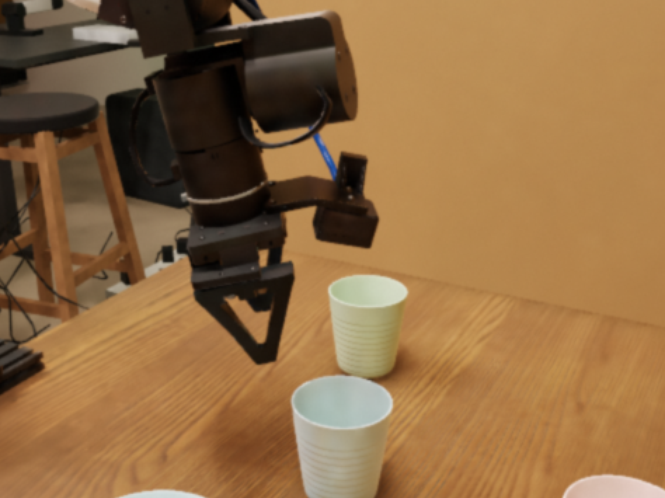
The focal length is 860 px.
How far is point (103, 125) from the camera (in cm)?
236.0
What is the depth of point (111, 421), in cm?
77.9
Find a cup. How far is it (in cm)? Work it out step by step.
Pixel: (337, 455)
Endpoints: (297, 443), (385, 443)
Size in pixels = 385 - 297 = 88 px
Actual size ≈ 6.6 cm
Distance from the camera = focal length * actual size / size in pixels = 860 * 6.6 / 88 = 64.5 cm
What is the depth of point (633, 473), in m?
0.695
